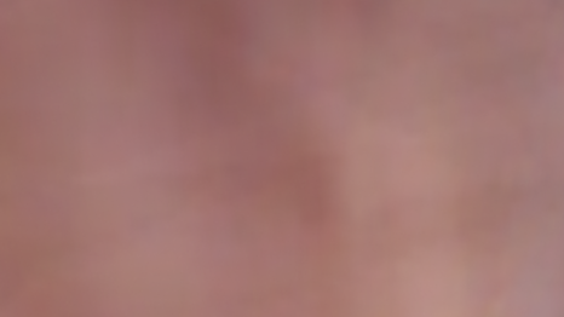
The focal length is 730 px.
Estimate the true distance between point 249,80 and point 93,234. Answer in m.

roughly 0.02 meters

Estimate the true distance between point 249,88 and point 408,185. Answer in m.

roughly 0.02 meters

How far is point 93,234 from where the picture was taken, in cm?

7 centimeters or so.

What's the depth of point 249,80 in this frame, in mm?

Roughly 67 millimeters.

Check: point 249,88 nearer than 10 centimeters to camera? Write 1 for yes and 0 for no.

1

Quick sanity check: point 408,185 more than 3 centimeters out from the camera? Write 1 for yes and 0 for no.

1

